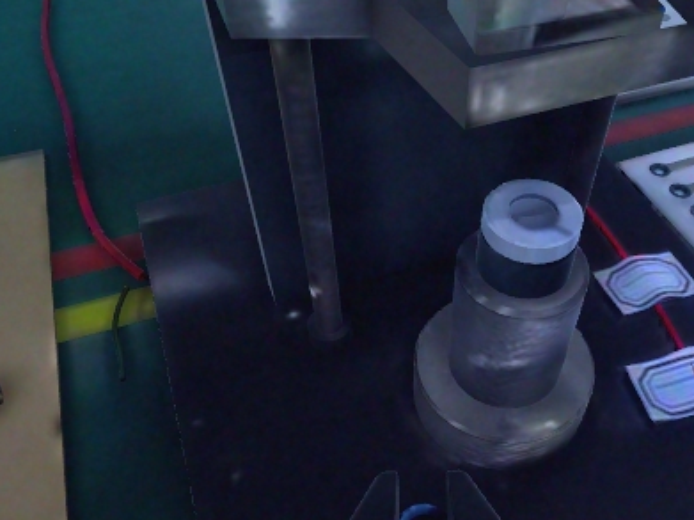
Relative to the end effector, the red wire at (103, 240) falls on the left.
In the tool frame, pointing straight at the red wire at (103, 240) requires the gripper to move down.
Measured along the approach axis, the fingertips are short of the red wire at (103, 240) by 0.189 metres.
